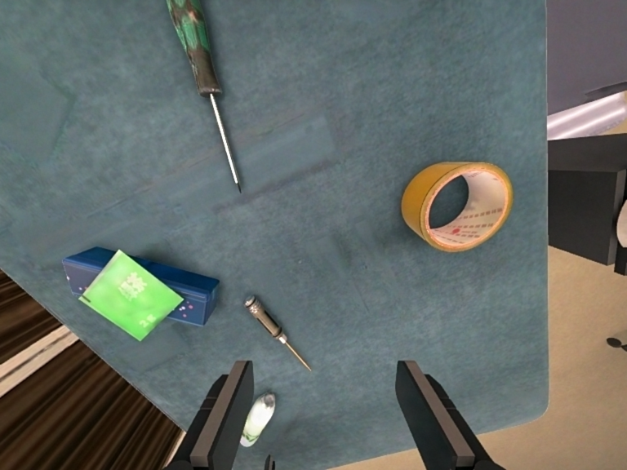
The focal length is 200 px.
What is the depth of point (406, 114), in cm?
21.2
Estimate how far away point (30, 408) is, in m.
0.434
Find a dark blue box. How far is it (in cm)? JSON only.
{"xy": [207, 285], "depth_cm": 26.1}
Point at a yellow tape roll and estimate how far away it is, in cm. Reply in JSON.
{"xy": [478, 223], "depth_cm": 22.3}
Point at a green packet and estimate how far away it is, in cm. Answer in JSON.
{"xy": [137, 292], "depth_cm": 23.1}
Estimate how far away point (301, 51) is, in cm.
19.3
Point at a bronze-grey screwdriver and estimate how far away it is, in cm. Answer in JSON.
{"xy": [269, 327], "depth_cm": 28.9}
